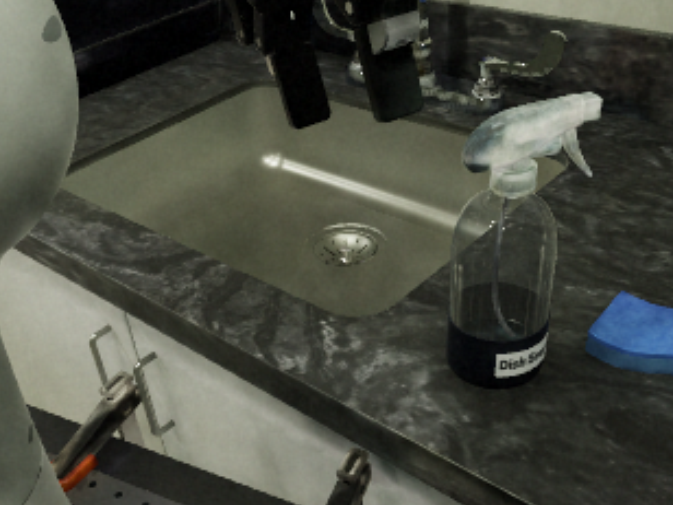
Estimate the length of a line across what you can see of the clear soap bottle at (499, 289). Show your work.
Actual span ≈ 7.1 cm
Edges: (450, 287), (550, 293)
Span in pixels = sqrt((550 - 450)^2 + (293 - 287)^2) = 100 px
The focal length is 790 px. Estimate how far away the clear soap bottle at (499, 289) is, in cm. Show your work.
Distance from the camera = focal length * actual span / span in pixels = 790 * 7.1 / 100 = 56.1 cm
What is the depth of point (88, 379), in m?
1.023
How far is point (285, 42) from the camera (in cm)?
38.8
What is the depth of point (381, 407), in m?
0.613
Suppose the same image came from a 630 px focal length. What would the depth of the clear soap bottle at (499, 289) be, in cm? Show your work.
Distance from the camera = focal length * actual span / span in pixels = 630 * 7.1 / 100 = 44.7 cm
